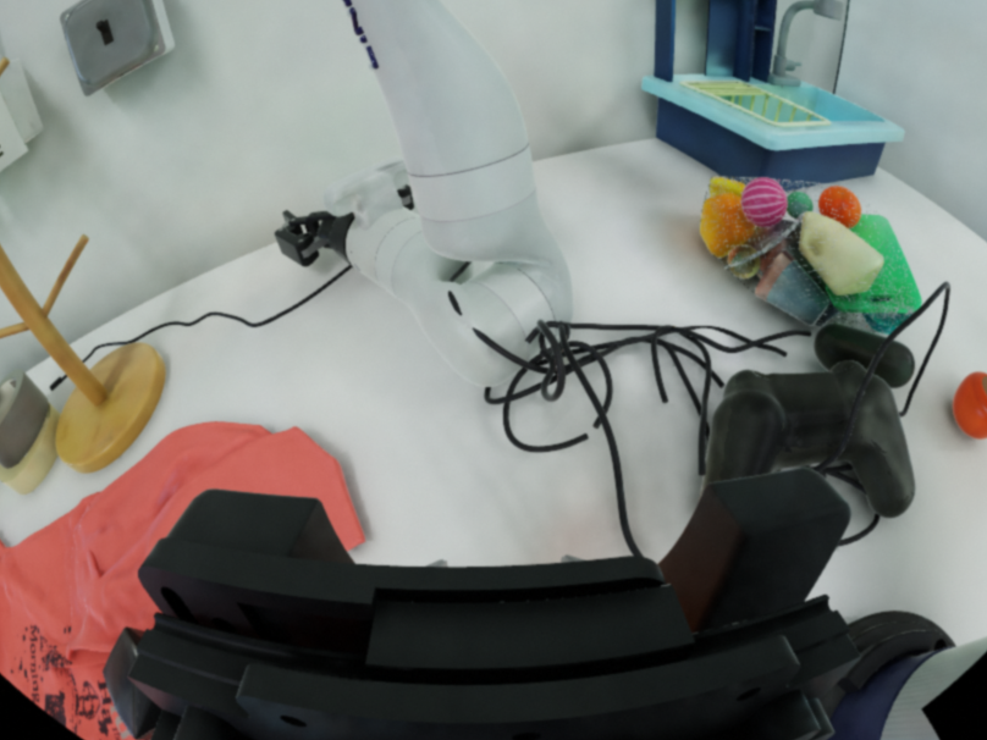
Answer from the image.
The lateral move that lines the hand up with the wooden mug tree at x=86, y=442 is 394 mm left.
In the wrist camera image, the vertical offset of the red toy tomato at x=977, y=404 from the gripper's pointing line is 9 mm up.
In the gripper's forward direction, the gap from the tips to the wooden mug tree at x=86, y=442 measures 139 mm.
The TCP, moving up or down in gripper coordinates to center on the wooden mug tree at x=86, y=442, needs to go 55 mm down.
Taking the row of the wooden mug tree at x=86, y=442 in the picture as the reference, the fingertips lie below it.
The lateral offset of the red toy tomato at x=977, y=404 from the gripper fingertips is 370 mm right.
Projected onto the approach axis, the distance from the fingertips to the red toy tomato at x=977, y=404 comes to 49 mm.
